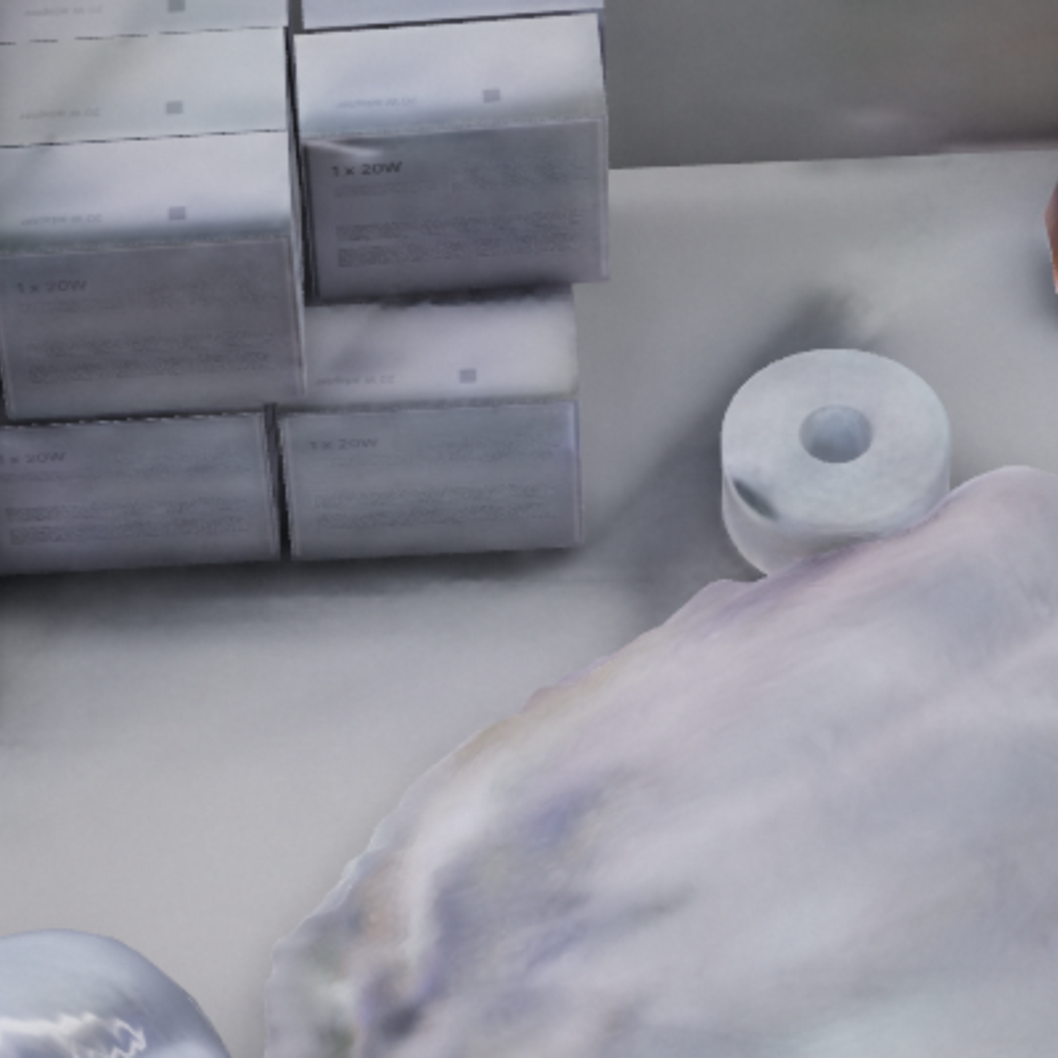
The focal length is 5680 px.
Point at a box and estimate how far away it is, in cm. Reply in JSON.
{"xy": [472, 160], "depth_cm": 181.7}
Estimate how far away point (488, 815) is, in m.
1.774
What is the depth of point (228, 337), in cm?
181.3
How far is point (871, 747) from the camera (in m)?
1.780
